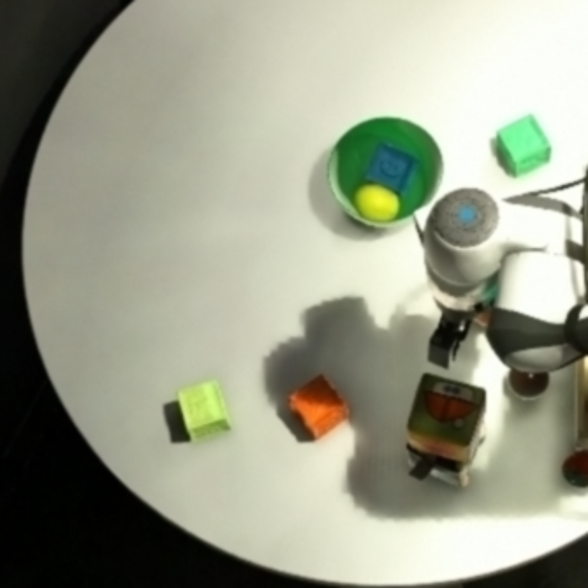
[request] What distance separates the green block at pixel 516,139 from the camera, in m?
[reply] That's 2.69 meters.
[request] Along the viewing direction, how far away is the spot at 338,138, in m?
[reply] Approximately 2.77 meters.
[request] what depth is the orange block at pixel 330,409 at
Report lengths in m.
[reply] Its depth is about 2.57 meters.
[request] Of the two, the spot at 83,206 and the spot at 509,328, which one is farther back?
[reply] the spot at 83,206
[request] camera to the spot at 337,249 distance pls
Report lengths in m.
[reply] I'd say 2.71 meters.
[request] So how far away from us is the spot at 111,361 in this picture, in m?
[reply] Maybe 2.68 meters.
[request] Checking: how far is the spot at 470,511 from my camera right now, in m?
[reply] Roughly 2.56 meters from the viewpoint.
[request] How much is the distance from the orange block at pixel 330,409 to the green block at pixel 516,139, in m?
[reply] approx 0.45 meters
